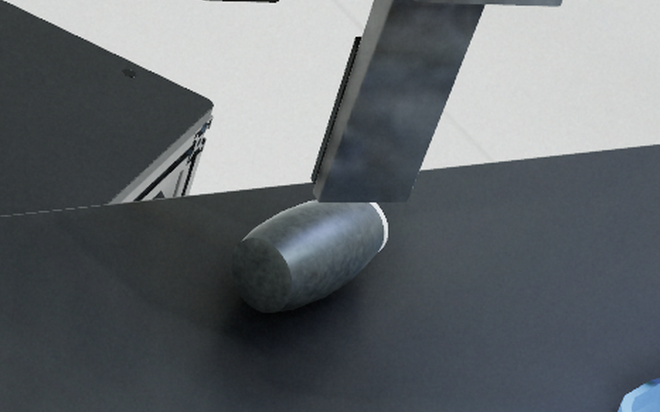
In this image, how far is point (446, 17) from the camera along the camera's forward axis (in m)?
0.568

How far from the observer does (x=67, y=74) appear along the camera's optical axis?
5.376ft

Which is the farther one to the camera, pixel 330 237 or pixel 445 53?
pixel 330 237

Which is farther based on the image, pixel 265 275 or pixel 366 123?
pixel 265 275

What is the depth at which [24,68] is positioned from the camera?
162.9cm

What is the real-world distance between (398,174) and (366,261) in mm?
118

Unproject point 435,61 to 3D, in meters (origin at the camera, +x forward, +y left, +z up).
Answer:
(0.576, -0.024, 0.033)

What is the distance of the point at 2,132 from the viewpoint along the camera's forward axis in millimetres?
1561

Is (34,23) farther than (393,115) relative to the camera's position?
Yes

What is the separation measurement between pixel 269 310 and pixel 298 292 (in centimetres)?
1.0

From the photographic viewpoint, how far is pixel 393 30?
565 millimetres

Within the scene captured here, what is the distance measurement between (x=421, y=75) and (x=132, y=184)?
3.259 feet

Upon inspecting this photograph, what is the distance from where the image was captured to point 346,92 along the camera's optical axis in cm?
58.0

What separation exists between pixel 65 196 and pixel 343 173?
0.948m

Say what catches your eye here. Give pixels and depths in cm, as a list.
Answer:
- black barrel-shaped cylinder (312,265): 68.9 cm

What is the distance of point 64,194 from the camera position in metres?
1.524

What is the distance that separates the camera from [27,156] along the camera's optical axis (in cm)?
154.7

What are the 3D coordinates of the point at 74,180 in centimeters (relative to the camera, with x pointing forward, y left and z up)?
(154.0, 15.7, 1.6)
